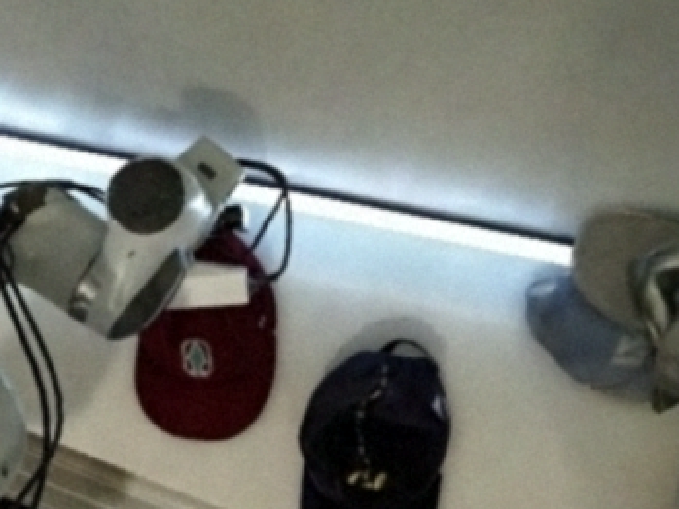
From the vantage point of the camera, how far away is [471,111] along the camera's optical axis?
0.820 m

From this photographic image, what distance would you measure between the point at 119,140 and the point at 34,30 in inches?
11.24

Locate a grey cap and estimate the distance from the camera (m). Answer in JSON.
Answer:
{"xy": [654, 255], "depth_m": 1.027}

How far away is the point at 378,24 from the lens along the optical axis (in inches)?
27.41

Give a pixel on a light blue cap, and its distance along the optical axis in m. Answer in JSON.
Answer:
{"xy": [574, 339], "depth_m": 1.086}

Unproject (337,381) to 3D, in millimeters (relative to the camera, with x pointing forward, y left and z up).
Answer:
(1050, 5, -153)

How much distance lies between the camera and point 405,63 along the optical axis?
0.750 m

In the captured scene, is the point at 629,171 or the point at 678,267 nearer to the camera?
the point at 629,171

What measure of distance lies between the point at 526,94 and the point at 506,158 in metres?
0.147

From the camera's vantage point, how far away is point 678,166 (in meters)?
0.858

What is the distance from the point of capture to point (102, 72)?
2.909 feet

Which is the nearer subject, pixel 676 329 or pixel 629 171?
pixel 629 171

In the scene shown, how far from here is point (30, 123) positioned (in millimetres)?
1112

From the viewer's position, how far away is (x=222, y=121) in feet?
3.092

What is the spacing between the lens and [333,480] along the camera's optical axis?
40.59 inches

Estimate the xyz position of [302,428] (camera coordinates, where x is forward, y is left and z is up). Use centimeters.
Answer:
(104.4, 4.7, -20.9)

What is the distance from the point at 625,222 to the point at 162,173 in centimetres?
53.3

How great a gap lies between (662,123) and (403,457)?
490 millimetres
